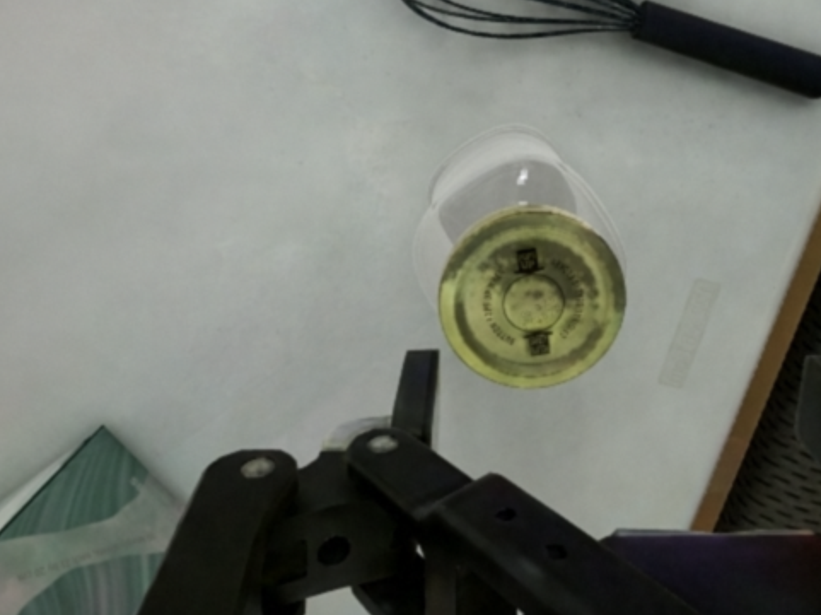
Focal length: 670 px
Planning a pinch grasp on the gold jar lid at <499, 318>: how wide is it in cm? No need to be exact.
6 cm

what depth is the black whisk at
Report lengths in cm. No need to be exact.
35 cm

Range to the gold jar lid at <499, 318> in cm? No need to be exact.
23 cm

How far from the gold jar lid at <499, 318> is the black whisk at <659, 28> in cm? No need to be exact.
20 cm

